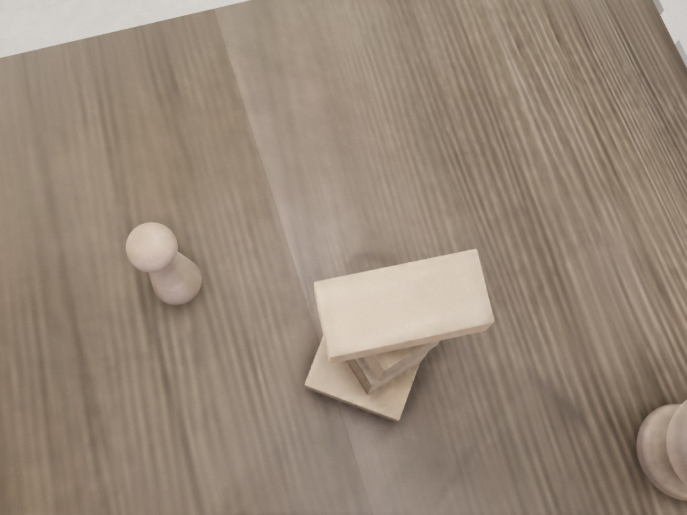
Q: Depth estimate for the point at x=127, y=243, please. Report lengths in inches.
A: about 11.1 inches
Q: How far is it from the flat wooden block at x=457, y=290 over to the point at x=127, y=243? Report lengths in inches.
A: about 5.2 inches
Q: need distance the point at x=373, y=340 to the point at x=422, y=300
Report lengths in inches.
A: about 0.9 inches
